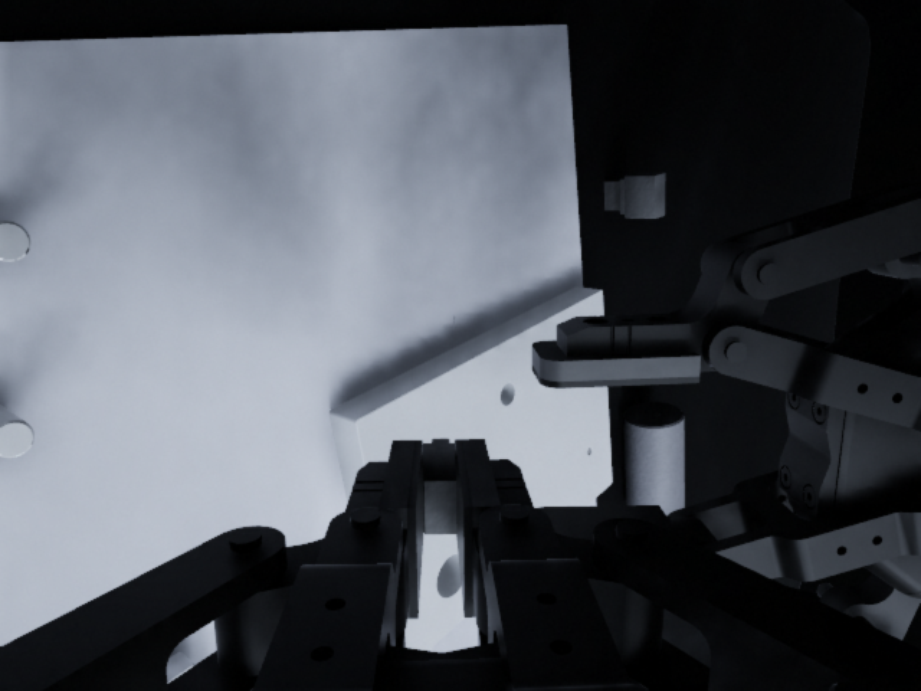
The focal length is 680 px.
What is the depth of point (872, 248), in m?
0.16
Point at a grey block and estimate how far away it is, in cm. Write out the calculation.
Pixel: (633, 192)
Endpoints: (604, 195), (664, 195)
Size in pixels = 664 - 604 = 60 px
Actual size ≈ 3.0 cm
Depth = focal length × actual size / size in pixels = 680 × 3.0 / 60 = 34.0 cm
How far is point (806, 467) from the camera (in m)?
0.18
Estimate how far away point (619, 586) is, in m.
0.10
